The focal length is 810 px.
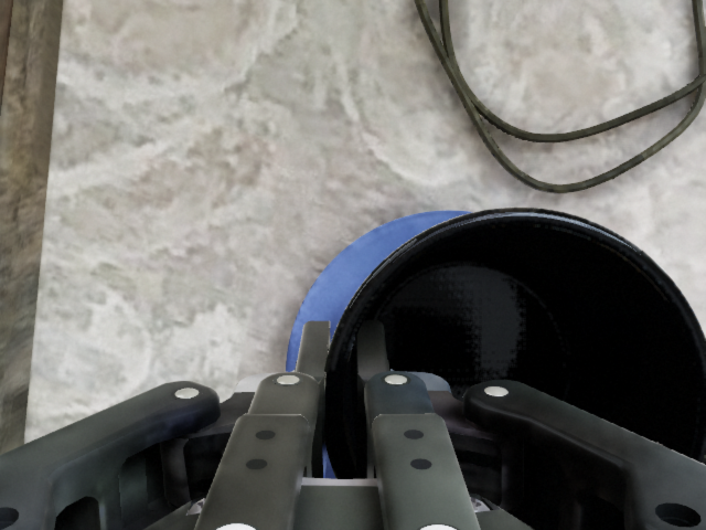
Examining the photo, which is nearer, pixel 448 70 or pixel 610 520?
pixel 610 520

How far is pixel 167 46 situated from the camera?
295mm

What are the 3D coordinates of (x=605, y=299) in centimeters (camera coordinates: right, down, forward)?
(6.4, 0.9, 20.7)

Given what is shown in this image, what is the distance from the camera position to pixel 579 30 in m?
0.295

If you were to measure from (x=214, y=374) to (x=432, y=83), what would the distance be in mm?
132

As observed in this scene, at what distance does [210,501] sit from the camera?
0.107 m

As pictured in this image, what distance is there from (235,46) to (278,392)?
18.0 cm

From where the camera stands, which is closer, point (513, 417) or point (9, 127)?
point (513, 417)

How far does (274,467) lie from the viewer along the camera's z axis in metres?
0.115

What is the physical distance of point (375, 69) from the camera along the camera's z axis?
294mm

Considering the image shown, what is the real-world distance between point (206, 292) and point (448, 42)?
0.124 metres

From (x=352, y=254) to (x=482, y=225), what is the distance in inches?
4.15

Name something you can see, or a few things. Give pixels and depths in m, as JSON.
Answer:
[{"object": "black cable", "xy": [471, 98], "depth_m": 0.288}]

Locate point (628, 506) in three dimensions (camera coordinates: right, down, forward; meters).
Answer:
(0.040, 0.035, 0.118)

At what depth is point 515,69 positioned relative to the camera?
29.4cm

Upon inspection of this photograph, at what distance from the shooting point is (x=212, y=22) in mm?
295

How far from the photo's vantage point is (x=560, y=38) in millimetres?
295

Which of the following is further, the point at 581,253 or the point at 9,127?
the point at 9,127
